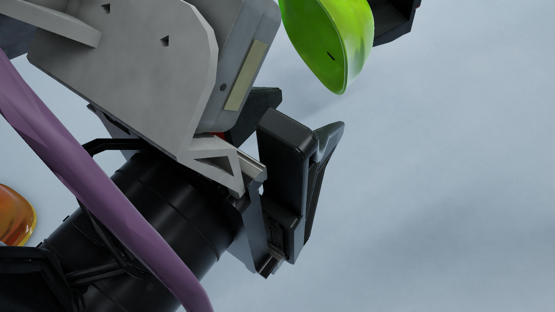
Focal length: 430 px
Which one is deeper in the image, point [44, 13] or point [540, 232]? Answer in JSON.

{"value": "point [540, 232]"}

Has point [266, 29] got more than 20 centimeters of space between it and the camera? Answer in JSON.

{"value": false}

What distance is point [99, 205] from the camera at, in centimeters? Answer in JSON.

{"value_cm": 7.1}

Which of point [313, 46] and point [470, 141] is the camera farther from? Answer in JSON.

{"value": "point [470, 141]"}

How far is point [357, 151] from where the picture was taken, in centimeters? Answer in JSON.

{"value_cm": 49.1}

